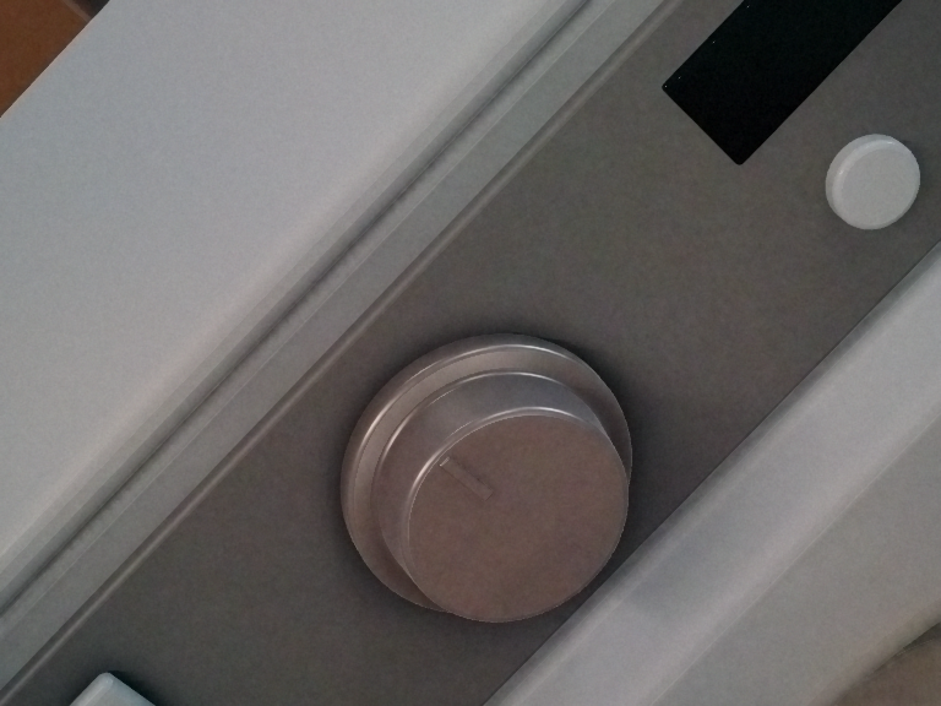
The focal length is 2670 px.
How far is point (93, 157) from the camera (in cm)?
49.4
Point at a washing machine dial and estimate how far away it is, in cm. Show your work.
Pixel: (516, 423)
Edge pixels: (471, 618), (500, 333)
Apparent size = √((500 - 471)² + (618 - 333)²) = 286 px
Actual size ≈ 4.6 cm
Depth = focal length × actual size / apparent size = 2670 × 4.6 / 286 = 42.9 cm
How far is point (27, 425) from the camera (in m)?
0.442
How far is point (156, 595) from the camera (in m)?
0.435
